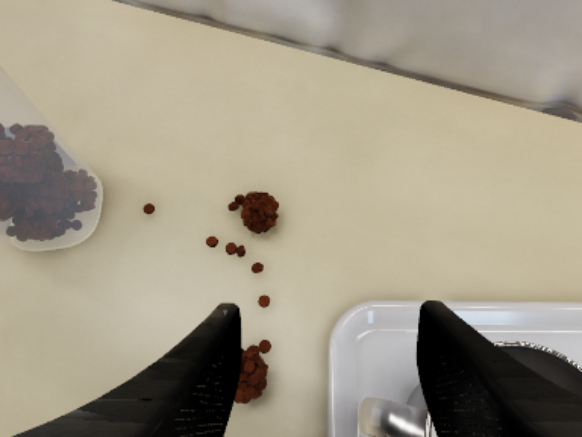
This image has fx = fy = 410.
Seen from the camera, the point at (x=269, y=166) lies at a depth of 12.6 inches.
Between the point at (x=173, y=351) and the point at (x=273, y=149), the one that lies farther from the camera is the point at (x=273, y=149).
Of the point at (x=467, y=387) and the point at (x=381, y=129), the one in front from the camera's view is the point at (x=467, y=387).
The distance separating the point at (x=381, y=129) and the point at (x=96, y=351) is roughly 10.0 inches.
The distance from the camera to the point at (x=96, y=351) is 10.7 inches.
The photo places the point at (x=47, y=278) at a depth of 11.6 inches.
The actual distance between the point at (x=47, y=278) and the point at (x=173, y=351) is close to 9.4 inches.
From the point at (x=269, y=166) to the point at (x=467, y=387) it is 9.9 inches.
